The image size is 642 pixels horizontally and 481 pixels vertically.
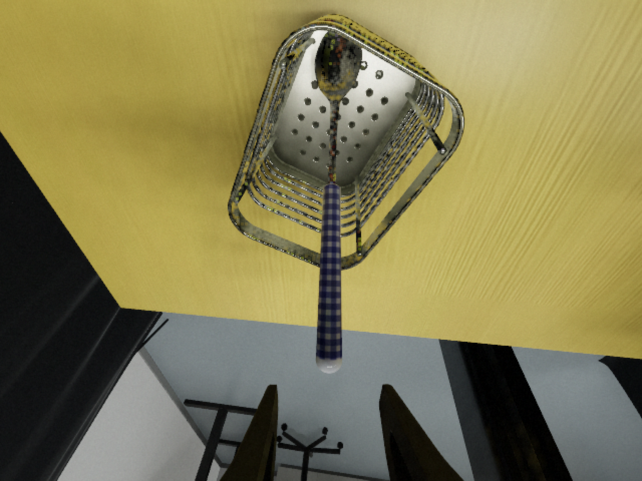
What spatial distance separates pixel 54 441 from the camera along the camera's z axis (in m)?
0.92

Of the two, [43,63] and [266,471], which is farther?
[43,63]

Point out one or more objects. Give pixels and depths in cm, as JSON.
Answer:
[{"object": "wire cutlery holder", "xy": [384, 73], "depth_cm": 17.9}, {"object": "utensil", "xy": [335, 82], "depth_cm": 16.8}]

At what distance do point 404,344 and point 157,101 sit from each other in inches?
65.24

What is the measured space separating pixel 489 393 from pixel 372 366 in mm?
1378

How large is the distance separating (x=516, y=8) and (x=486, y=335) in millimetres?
319

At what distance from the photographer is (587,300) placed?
30.3 cm

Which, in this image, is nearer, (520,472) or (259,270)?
(259,270)

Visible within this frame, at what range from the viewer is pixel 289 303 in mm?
349

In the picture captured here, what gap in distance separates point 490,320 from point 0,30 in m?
0.50

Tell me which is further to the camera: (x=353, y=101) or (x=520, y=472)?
(x=520, y=472)

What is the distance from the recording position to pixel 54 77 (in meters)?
0.20

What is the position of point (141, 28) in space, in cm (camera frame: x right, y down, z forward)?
(-11.7, -13.8, 18.2)

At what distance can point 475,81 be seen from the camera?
18.9cm

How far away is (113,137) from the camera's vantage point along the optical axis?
0.758ft

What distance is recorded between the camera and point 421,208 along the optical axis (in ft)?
0.82

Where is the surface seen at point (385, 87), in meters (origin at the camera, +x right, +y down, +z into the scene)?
(0.040, -0.096, 0.184)

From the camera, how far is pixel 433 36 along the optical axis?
17.5 cm
